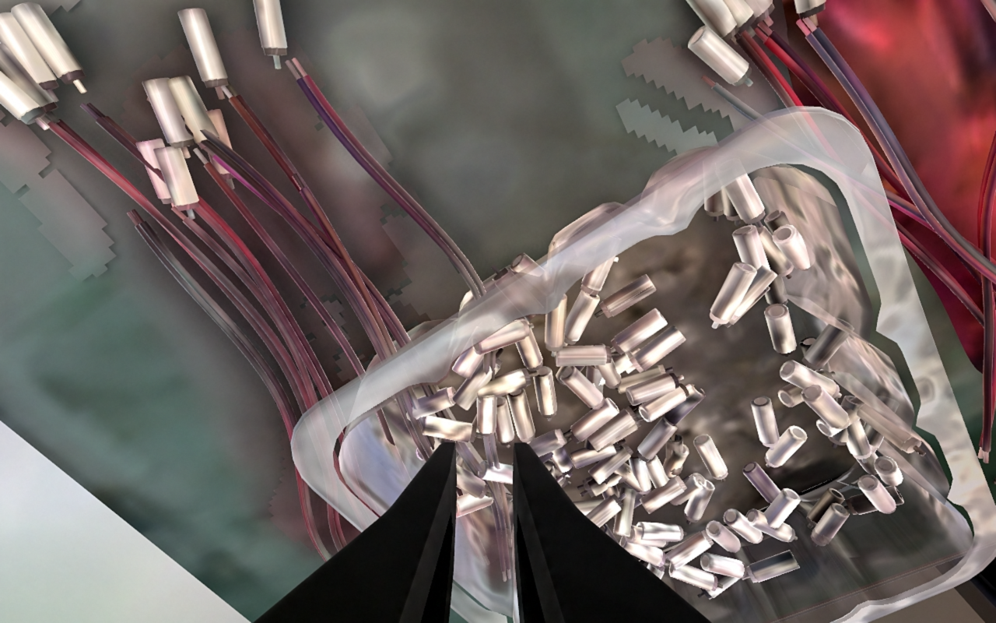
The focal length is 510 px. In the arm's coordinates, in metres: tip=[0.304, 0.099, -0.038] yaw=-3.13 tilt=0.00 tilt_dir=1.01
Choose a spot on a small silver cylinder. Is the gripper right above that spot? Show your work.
Small silver cylinder: pixel (482, 410)
Spot straight below the gripper: (485, 414)
Offset right in the picture ≈ -0.001 m
Offset up in the picture ≈ 0.001 m
Picture right, in the arm's axes = (cos(yaw), sin(yaw)) = (cos(-3.13), sin(-3.13)) = (-1.000, -0.012)
Picture up, in the arm's axes = (-sin(yaw), cos(yaw)) = (0.012, -1.000)
Move = offset right × picture right + offset up × picture up = -0.001 × (-1.000, -0.012) + 0.001 × (0.012, -1.000) = (0.001, -0.001) m
New position = tip + move = (0.304, 0.099) + (0.001, -0.001) = (0.305, 0.098) m
Length of the move = √(0.001² + (-0.001)²) = 0.001 m
Lined up (within 0.02 m)? 0.001 < 0.02, so yes
